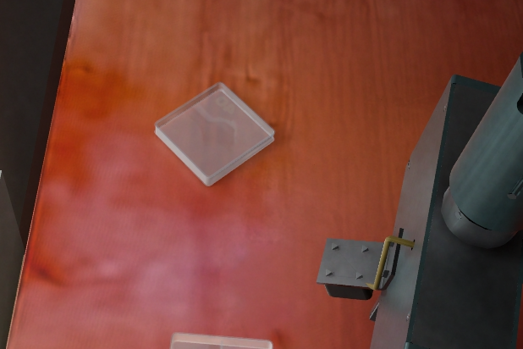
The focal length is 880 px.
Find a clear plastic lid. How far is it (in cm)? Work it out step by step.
Pixel: (199, 130)
Opposite edges: (178, 157), (249, 106)
Apparent size = sqrt((249 - 178)^2 + (157 - 106)^2) = 87 px
Actual size ≈ 7.1 cm
Distance from the camera = focal length * actual size / apparent size = 880 * 7.1 / 87 = 71.8 cm
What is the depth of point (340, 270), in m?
0.456
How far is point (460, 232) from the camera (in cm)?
37.8
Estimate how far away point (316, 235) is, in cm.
63.3
